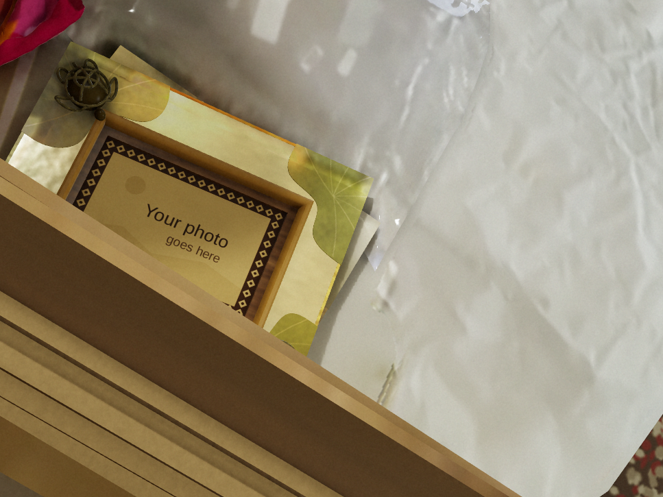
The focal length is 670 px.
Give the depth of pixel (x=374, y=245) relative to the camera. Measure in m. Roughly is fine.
Approx. 0.51 m.
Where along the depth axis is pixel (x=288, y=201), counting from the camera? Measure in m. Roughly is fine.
Approx. 0.46 m.
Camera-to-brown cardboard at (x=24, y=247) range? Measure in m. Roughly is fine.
Approx. 0.24 m.
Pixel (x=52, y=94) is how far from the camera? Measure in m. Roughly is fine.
Approx. 0.43 m.
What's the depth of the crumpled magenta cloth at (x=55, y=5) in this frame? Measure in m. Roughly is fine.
Approx. 0.44 m.
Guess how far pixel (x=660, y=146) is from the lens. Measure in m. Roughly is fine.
Approx. 0.58 m.
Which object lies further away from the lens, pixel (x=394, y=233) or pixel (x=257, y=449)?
Pixel (x=394, y=233).
